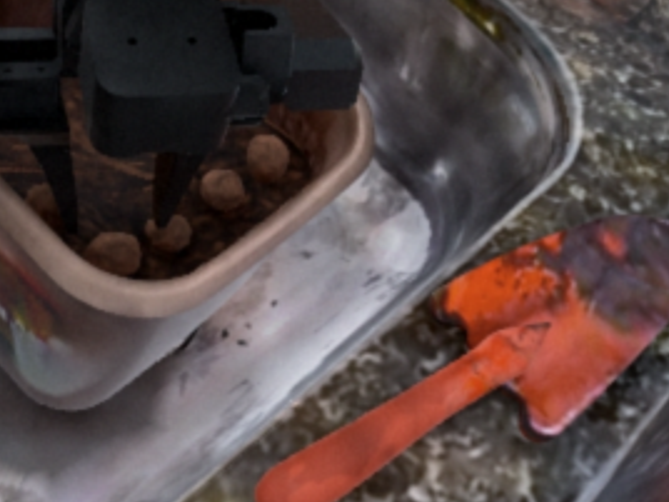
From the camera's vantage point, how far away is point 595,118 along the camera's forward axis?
561 mm

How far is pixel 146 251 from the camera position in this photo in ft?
1.467

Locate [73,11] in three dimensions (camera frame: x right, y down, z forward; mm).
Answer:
(-90, -83, 311)

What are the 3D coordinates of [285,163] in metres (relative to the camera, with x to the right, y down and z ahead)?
(-0.026, -0.047, 0.496)

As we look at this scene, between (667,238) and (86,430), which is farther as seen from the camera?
(86,430)

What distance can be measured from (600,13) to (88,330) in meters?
0.395

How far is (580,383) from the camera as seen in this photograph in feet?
1.447

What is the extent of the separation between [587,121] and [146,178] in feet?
0.851

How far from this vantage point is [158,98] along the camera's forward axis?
28.5 centimetres

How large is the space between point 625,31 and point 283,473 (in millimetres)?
411

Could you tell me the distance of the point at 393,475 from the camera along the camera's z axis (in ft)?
1.288

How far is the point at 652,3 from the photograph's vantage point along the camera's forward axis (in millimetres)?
647

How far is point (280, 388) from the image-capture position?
583mm

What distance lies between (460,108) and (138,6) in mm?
381

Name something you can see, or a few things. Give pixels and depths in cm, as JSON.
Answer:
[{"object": "soil clod", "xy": [260, 158], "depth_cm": 49.1}, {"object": "orange trowel", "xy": [557, 328], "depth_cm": 46.2}]

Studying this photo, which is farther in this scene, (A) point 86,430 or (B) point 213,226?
(A) point 86,430

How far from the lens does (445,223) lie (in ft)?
2.210
